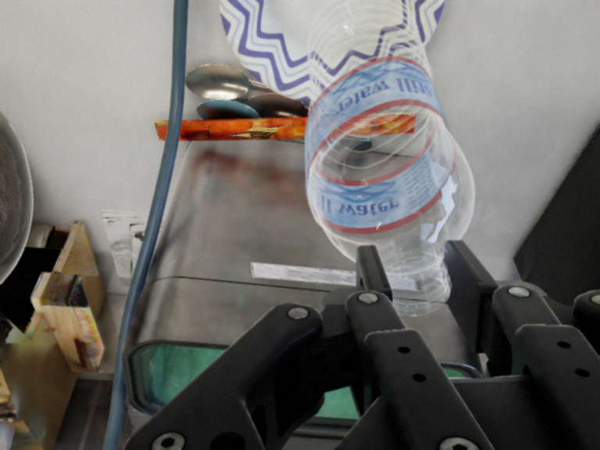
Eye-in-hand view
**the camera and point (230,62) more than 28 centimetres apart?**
Yes

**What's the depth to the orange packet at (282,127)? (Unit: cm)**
41.0

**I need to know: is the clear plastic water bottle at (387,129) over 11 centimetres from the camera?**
Yes

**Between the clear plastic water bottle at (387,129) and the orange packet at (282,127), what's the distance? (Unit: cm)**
23.8

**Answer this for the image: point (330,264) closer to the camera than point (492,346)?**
No

